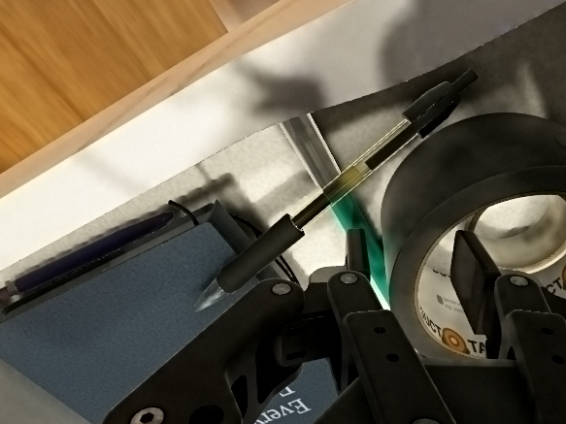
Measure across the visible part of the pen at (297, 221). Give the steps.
Actual size ≈ 14.2 cm
Edge pixels: (193, 311), (474, 72)
Size in pixels = √((474 − 193)² + (311 − 72)²) = 369 px
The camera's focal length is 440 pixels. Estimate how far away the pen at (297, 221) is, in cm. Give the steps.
Distance = focal length × actual size ÷ size in pixels = 440 × 14.2 ÷ 369 = 16.9 cm
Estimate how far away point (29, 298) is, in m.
0.21
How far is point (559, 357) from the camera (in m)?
0.09
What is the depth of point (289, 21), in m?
0.09
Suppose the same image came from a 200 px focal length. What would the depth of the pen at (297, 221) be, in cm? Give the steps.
Distance = focal length × actual size ÷ size in pixels = 200 × 14.2 ÷ 369 = 7.7 cm
